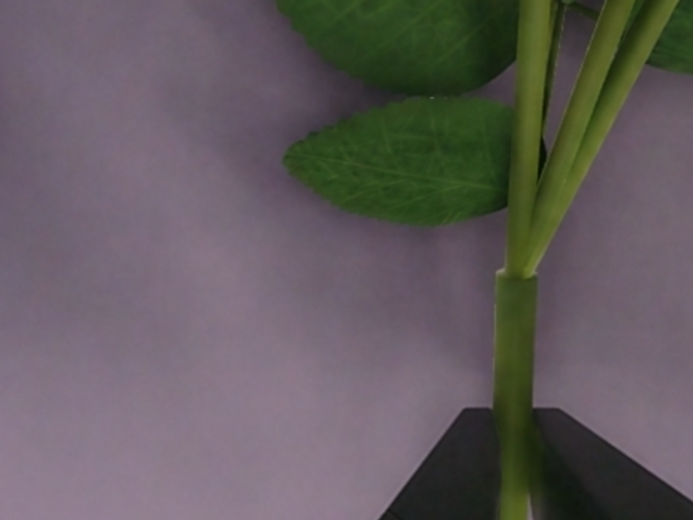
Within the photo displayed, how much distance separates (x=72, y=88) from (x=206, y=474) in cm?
6.5

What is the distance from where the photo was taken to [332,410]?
0.14 meters

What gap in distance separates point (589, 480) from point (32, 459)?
9.4cm

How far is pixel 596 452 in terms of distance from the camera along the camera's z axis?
0.314 ft

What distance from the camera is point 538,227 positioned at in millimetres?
100

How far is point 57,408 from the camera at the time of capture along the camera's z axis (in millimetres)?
139

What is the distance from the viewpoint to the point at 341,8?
93 millimetres

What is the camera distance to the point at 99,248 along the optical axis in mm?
127

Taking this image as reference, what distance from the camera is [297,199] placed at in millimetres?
122

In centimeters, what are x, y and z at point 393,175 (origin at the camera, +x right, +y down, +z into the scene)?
(0.6, -1.0, 9.7)

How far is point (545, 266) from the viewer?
0.12 m

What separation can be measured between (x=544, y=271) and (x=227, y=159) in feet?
0.16

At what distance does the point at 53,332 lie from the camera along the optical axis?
133 millimetres

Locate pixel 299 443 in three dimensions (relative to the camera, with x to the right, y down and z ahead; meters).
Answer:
(-0.007, 0.029, 0.139)

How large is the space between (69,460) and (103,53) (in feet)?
0.22

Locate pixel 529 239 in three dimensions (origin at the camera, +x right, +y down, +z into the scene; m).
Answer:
(0.022, -0.003, 0.101)
